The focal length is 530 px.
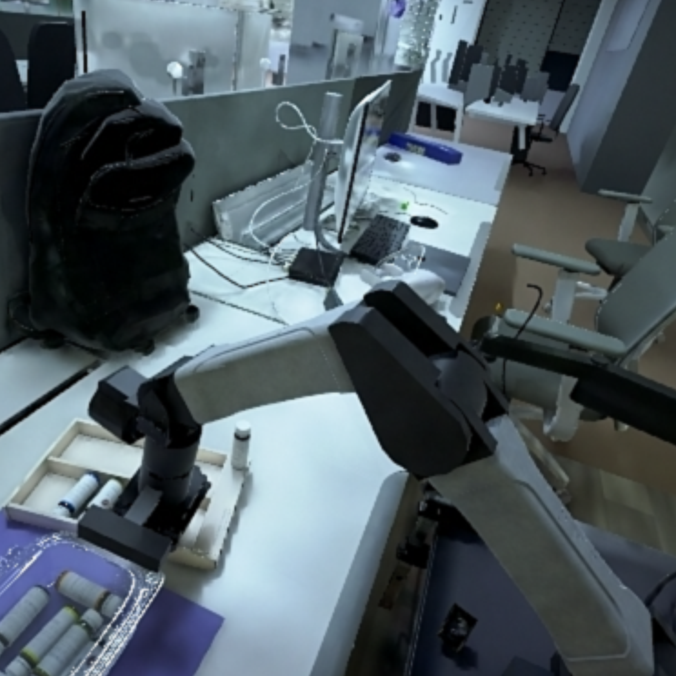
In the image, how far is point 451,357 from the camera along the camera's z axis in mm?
394

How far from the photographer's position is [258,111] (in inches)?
64.39

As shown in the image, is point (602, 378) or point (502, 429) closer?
point (502, 429)

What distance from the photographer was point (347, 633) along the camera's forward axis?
24.53 inches

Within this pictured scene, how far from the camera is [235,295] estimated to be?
129.2 cm

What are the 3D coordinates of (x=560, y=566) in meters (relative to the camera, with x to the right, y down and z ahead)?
(0.152, 0.158, 0.376)

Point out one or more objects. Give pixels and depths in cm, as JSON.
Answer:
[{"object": "keyboard", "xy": [369, 246], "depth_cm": 168.0}, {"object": "clear plastic container", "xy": [84, 609], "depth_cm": 50.8}, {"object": "monitor", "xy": [351, 166], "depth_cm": 137.1}, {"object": "black bag", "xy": [88, 289], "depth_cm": 90.5}]

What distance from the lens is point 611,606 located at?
15.08 inches

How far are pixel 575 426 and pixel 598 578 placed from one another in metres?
1.36

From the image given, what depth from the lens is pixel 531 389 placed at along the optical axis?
5.692 feet

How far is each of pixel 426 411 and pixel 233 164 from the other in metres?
1.42

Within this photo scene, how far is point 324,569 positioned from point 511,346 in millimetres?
383

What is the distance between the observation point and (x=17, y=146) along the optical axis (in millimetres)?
841

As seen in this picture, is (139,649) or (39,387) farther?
(39,387)

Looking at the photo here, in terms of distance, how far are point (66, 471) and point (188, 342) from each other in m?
0.41

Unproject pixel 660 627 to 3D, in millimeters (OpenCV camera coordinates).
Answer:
(241, 218, 415)

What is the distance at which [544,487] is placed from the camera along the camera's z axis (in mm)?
389

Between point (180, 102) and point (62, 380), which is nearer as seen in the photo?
point (62, 380)
